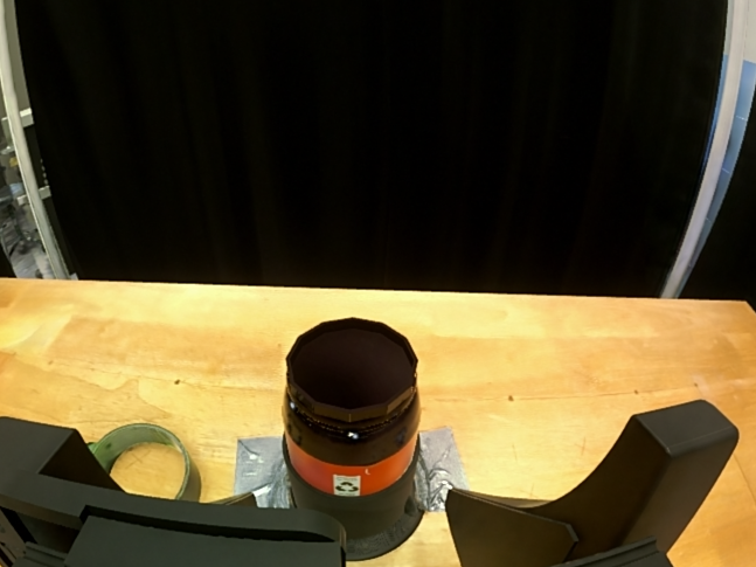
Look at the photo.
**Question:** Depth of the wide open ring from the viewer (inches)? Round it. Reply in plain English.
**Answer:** It's roughly 11 inches from the lens.

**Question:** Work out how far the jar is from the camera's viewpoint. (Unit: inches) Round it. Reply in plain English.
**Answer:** Around 7 inches.

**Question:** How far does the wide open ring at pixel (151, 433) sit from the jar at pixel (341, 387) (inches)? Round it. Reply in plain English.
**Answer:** They're about 7 inches apart.

